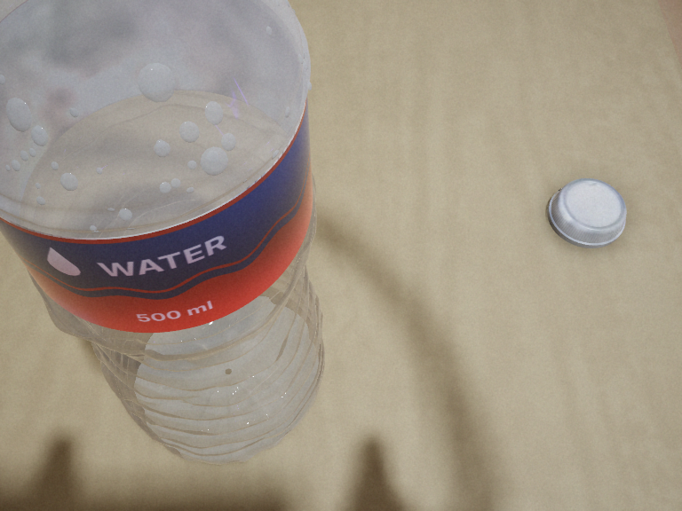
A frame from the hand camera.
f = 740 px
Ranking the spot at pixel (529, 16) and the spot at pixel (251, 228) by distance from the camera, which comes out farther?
The spot at pixel (529, 16).
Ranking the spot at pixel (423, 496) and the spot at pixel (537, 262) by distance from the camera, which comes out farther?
The spot at pixel (537, 262).
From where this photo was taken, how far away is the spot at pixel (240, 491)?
10 inches.
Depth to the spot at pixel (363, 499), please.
9 inches.
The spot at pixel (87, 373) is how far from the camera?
10 inches.
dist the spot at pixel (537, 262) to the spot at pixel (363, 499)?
4 inches.
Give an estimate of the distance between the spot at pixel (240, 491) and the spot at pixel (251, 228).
5 inches.
